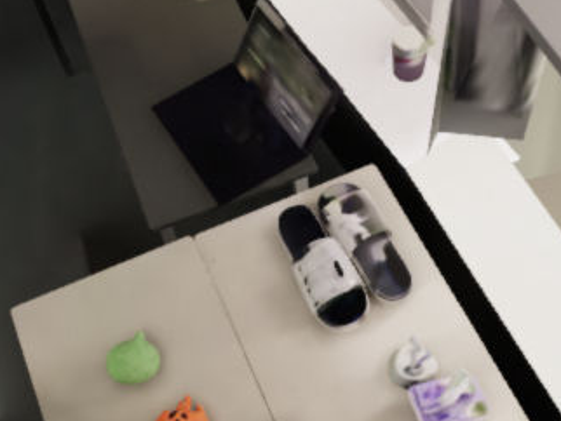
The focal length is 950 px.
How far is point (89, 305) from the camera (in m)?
1.905
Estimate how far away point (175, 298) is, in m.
1.877
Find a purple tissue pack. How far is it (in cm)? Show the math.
Position in the image: (438, 418)
Opposite edges: (416, 414), (482, 390)
Apparent size = sqrt((482 - 416)**2 + (414 - 390)**2) = 70 px
True size ~ 12.1 cm
Distance = focal length * true size / apparent size = 950 * 12.1 / 70 = 164.2 cm
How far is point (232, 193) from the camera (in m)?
2.116
